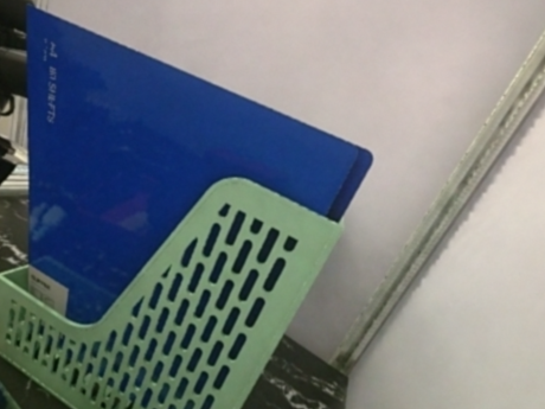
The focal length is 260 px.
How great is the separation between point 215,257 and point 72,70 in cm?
16.4

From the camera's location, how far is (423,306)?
0.352 metres

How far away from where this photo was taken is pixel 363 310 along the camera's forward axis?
17.94 inches

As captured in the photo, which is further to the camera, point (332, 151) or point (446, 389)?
point (446, 389)

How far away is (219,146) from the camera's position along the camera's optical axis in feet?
0.574

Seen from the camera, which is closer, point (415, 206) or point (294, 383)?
point (294, 383)

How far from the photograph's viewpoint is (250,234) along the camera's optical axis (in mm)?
167

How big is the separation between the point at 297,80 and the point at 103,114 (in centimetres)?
36.4

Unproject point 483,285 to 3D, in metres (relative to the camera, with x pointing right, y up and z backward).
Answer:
(0.202, -0.082, -0.260)

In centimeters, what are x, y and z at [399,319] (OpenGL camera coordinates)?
(19.1, -18.1, -40.1)

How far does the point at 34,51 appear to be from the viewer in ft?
0.618

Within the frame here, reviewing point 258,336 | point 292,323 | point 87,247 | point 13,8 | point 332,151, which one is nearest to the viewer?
point 332,151

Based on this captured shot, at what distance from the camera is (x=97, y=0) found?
0.624m

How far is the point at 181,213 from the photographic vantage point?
0.192m

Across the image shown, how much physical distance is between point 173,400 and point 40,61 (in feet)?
0.900

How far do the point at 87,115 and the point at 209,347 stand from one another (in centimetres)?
19.2

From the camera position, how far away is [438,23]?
41.0 centimetres

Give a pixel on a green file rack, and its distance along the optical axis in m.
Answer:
(276, 306), 0.168 m
